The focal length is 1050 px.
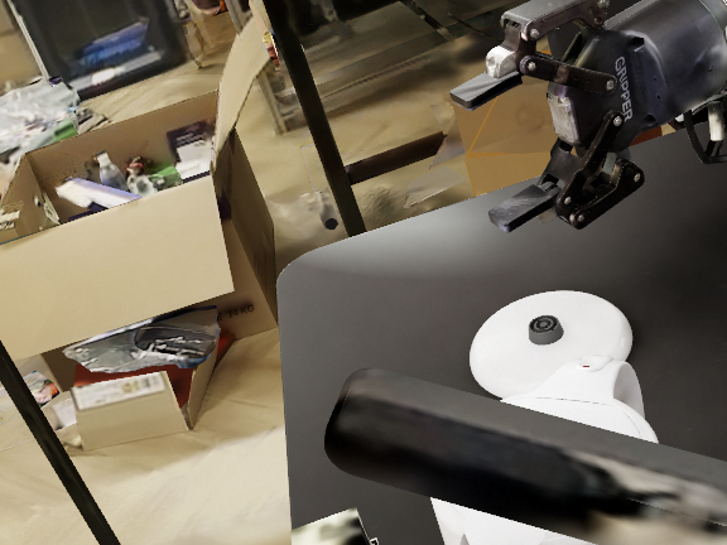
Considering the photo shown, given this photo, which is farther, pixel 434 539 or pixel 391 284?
pixel 391 284

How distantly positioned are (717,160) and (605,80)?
14.3 centimetres

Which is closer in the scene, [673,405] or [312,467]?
[673,405]

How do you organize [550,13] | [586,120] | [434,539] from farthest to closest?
[434,539]
[586,120]
[550,13]

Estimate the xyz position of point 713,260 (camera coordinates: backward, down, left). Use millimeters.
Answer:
(-921, -10, -307)

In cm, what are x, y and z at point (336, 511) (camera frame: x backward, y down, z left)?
(-80.3, 18.3, 2.1)

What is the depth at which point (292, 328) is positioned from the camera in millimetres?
1036

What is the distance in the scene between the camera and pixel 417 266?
1.06 metres

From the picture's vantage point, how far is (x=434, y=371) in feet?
2.99

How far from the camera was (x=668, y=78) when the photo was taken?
627mm

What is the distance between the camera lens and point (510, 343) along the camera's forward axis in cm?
88.2

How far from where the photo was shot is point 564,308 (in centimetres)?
90.0

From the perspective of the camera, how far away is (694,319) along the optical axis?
863 millimetres

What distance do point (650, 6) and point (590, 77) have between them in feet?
0.21

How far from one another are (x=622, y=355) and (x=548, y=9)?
339mm

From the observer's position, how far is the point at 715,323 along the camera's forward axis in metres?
0.85

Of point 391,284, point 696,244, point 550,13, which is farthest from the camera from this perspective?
point 391,284

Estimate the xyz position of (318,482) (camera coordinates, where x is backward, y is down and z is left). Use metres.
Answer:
(-0.836, 0.168, 0.036)

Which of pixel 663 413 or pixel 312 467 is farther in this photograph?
pixel 312 467

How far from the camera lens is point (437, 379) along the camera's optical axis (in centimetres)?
90.0

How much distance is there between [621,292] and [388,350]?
0.702ft

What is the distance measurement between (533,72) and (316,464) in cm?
39.3

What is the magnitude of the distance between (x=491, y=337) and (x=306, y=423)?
0.577ft
